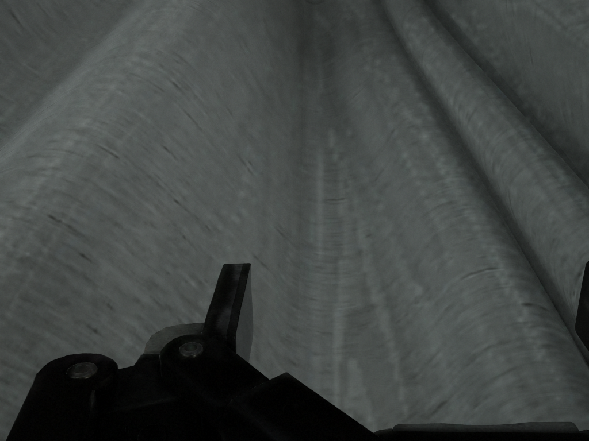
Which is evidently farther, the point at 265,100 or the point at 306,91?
the point at 306,91

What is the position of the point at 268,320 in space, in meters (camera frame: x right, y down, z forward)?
(-0.015, 0.057, 0.348)

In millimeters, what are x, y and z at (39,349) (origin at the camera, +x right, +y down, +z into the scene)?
(-101, 52, 243)

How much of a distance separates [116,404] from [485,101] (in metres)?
0.46

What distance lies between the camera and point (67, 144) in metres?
0.35

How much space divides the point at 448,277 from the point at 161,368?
293 millimetres

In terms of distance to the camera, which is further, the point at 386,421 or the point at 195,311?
the point at 195,311

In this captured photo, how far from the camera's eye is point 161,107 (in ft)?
1.42

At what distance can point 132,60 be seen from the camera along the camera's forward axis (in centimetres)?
46.8

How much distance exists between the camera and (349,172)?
1.867 feet

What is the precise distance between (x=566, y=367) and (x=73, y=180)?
26.8 cm

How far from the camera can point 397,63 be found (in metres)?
0.75

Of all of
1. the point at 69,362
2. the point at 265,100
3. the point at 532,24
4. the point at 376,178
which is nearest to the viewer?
the point at 69,362

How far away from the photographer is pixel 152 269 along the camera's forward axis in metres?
0.33

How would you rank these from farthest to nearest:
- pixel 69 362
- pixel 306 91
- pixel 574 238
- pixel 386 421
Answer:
pixel 306 91 > pixel 574 238 > pixel 386 421 > pixel 69 362

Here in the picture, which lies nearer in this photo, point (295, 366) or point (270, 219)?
point (295, 366)

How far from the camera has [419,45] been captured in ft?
2.35

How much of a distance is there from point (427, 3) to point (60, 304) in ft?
2.76

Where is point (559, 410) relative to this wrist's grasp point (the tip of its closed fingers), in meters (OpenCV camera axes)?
(0.086, 0.068, 0.097)

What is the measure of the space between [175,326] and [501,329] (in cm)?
23.5

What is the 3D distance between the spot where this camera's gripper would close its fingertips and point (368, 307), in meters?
0.22

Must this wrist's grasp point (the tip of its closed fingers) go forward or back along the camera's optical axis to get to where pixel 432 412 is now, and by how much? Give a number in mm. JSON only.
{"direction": "forward", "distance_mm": 135}

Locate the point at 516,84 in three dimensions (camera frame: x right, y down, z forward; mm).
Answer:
(217, -133, 595)

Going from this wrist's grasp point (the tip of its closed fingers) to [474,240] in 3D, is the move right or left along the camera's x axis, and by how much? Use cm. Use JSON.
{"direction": "right", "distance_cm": 8.7}

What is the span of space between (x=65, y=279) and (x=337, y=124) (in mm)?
452

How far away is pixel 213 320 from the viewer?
0.13 m

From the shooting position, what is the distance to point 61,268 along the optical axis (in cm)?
27.8
